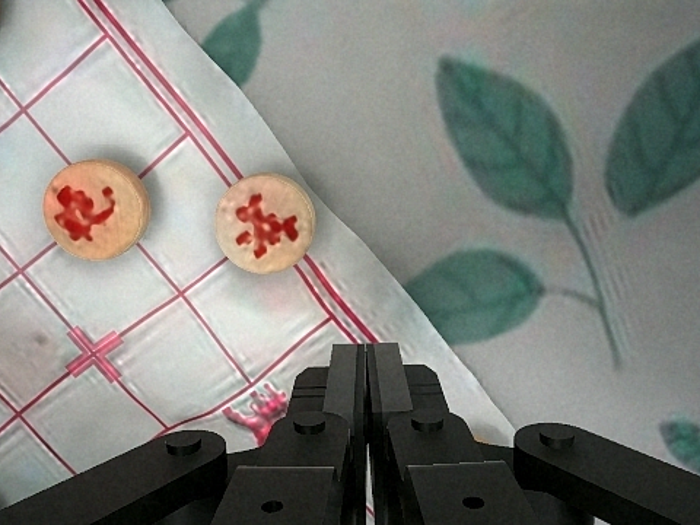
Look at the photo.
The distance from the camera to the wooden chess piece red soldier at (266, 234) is 18.2cm.
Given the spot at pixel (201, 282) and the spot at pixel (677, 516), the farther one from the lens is the spot at pixel (201, 282).
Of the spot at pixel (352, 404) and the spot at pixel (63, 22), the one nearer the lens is the spot at pixel (352, 404).
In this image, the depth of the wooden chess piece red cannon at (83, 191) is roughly 18.0cm.
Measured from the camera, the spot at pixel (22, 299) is 19.6cm away.
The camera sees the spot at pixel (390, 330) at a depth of 19.7cm.
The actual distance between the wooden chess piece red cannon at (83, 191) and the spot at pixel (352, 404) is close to 9.5cm.
